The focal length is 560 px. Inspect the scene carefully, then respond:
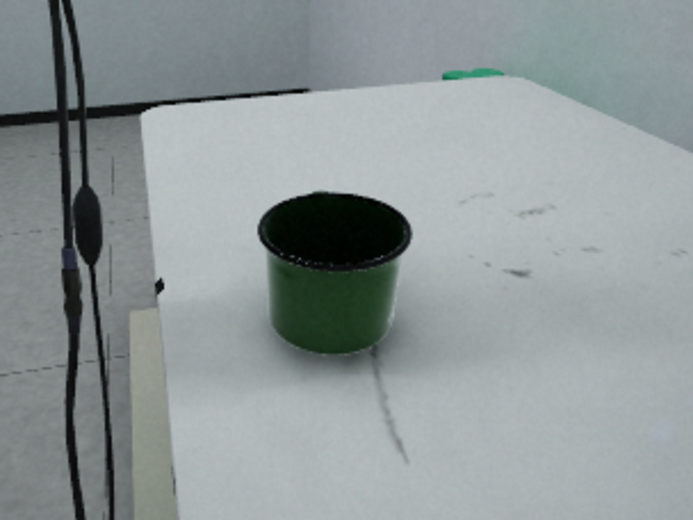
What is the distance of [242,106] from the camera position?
799 millimetres

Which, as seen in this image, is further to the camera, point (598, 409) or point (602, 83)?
point (602, 83)

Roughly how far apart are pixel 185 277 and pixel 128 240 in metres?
1.23

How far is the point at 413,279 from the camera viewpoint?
0.45m

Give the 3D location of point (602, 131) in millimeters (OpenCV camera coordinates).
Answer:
(306, -156, 749)

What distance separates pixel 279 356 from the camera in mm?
365

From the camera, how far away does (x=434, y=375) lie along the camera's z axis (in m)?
0.36

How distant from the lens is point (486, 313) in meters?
0.42

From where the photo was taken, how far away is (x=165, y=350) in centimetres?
36.2

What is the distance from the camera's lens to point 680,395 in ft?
1.19

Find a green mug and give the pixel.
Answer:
(343, 279)

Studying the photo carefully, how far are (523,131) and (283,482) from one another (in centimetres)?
58.4

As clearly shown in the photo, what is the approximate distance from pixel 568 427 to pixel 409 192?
0.30 metres

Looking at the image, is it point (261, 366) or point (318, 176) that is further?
point (318, 176)

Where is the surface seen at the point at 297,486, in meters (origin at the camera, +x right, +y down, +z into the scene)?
(-0.026, 0.116, 0.284)

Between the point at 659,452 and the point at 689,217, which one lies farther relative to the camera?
the point at 689,217

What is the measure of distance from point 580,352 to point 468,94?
564 millimetres

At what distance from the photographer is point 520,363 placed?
0.38 meters
